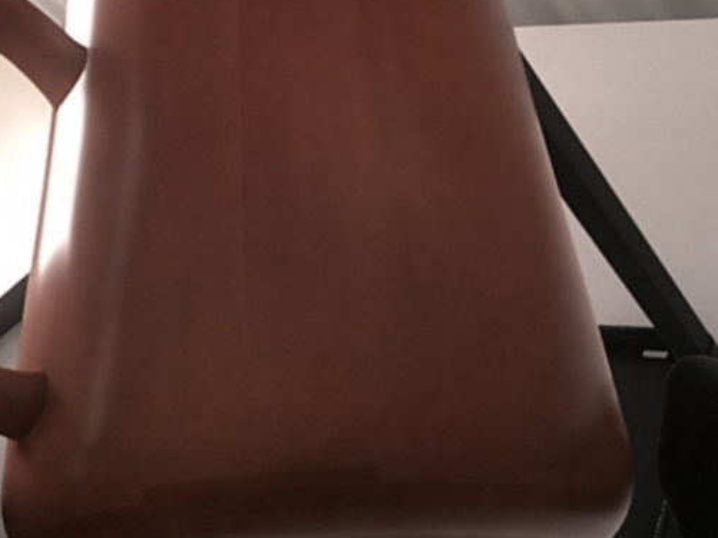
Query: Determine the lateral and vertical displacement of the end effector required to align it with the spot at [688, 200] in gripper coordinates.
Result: right: 17.5 cm and down: 5.9 cm
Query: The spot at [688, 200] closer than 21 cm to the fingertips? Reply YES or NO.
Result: NO
